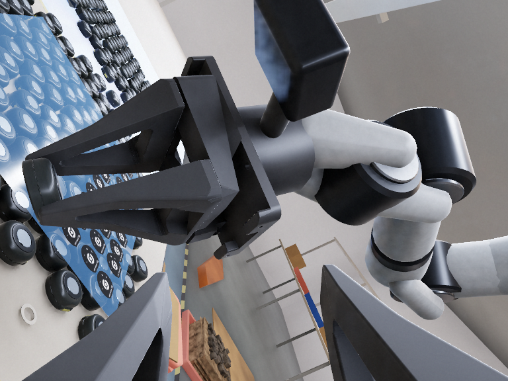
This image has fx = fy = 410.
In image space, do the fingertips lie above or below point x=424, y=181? Below
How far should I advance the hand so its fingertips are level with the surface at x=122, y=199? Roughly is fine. 0.07 m
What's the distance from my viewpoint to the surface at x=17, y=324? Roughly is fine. 0.25 m
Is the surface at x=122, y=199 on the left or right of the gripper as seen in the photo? Left
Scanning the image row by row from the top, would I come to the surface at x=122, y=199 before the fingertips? Yes
